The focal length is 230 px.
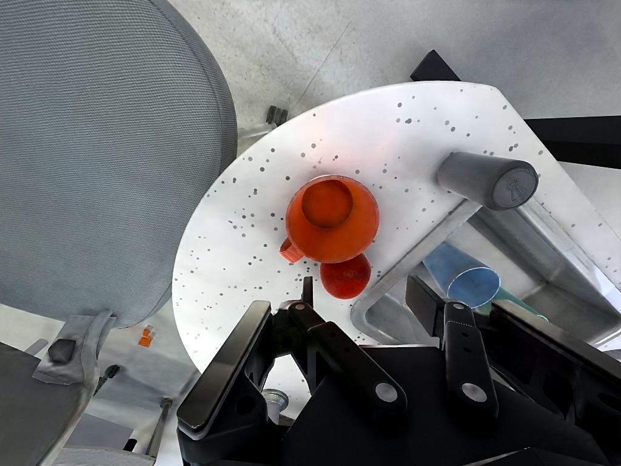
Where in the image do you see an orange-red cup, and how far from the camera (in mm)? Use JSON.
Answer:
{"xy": [322, 228], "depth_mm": 184}

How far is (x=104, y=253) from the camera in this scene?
30.4 cm

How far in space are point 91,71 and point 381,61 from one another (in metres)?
0.625

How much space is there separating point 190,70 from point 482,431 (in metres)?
0.312

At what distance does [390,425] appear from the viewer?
61mm

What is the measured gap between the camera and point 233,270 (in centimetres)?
20.4

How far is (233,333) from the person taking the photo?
91mm

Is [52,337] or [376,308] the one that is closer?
[376,308]

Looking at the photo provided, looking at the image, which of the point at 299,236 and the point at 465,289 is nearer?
the point at 299,236

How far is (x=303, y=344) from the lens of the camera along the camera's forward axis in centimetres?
11.5

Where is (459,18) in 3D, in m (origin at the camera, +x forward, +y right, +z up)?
(0.569, 0.368, 0.529)

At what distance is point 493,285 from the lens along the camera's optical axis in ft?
0.732

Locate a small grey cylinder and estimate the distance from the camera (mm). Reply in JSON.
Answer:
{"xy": [500, 181], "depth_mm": 120}

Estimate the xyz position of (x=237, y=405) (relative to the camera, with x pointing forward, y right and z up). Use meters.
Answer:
(0.068, -0.022, -0.051)

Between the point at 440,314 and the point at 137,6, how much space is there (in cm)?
33.6

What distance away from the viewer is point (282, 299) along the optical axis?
21.9 centimetres

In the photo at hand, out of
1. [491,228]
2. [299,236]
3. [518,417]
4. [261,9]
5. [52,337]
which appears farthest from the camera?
[52,337]

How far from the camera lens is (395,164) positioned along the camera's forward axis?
0.168 metres

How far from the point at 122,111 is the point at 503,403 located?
13.44 inches
